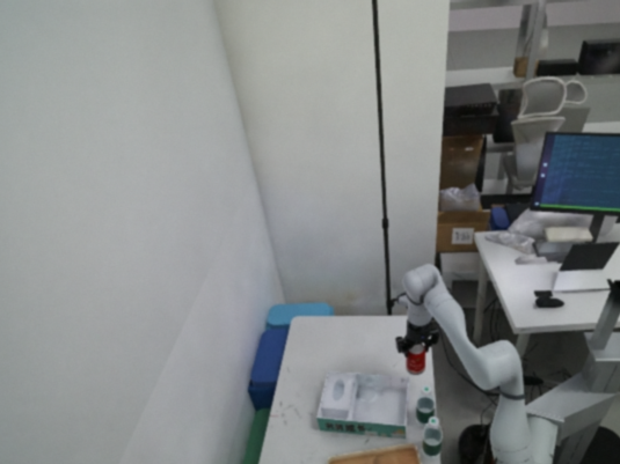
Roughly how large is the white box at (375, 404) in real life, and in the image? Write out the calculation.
True span ≈ 31.0 cm
Edges: (321, 401), (407, 407)
Apparent span = √((407 − 321)² + (407 − 401)²) = 86 px
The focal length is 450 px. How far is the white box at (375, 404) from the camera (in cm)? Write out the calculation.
Depth = focal length × true span / apparent span = 450 × 31.0 / 86 = 162.2 cm
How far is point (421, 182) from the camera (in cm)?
196.9
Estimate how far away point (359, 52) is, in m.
1.632
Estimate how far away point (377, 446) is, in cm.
151.9
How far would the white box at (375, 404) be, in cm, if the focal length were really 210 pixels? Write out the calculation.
Depth = focal length × true span / apparent span = 210 × 31.0 / 86 = 75.7 cm
